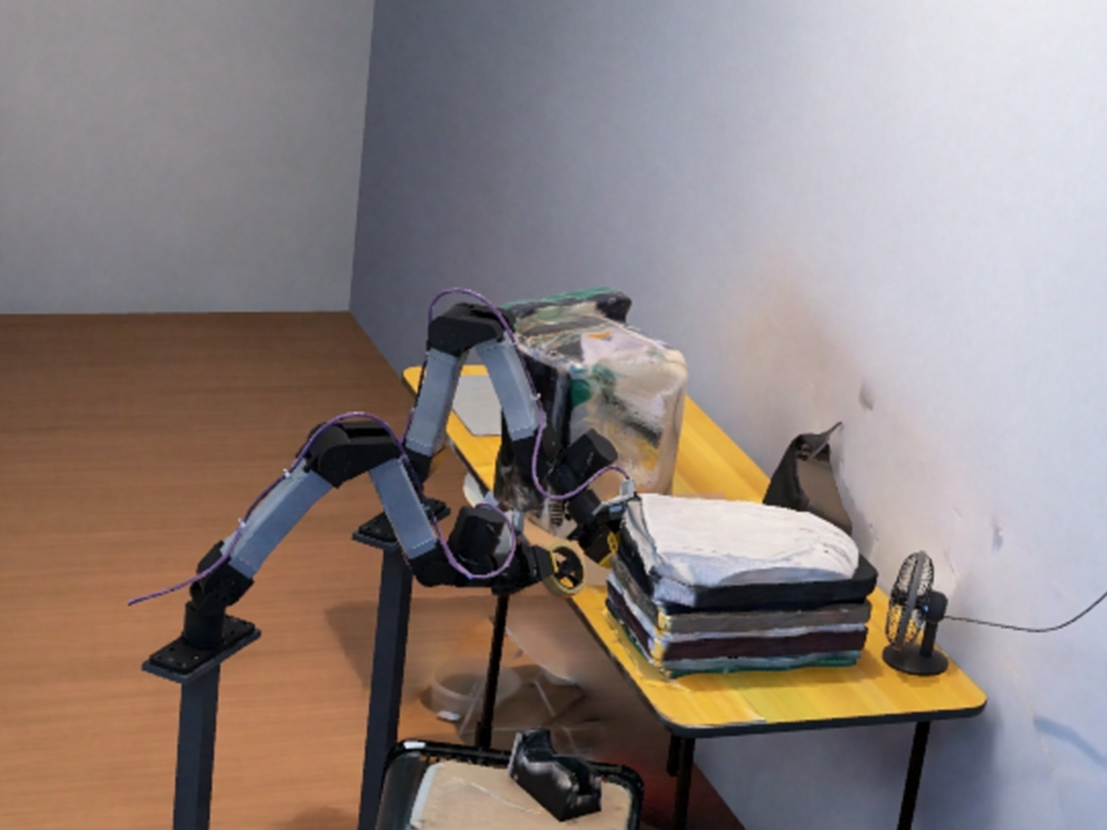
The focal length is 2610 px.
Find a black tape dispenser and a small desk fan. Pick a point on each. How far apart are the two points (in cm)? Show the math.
Black tape dispenser: pixel (577, 780), depth ≈ 401.2 cm
Small desk fan: pixel (910, 659), depth ≈ 429.5 cm
Offset across the image ≈ 56.1 cm
Depth offset = 429.5 − 401.2 = 28.3 cm
Total distance = √(offset across the image² + depth offset²) = √(56.1² + 28.3²) = 62.8 cm
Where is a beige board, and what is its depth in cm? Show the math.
Position in the image: (478, 816)
Opposite edges: (418, 795), (627, 823)
Size in the image = √((627 − 418)² + (823 − 795)²) = 211 px
Physical size ≈ 32.3 cm
Depth = focal length × physical size ÷ size in the image = 2610 × 32.3 ÷ 211 = 399.5 cm
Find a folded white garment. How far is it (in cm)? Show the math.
Position in the image: (771, 551)
Opposite edges: (632, 536), (858, 555)
Size in the image = √((858 − 632)² + (555 − 536)²) = 227 px
Physical size ≈ 36.7 cm
Depth = focal length × physical size ÷ size in the image = 2610 × 36.7 ÷ 227 = 422.0 cm
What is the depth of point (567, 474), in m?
4.43
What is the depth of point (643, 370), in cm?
455.6
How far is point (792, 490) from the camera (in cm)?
460.7
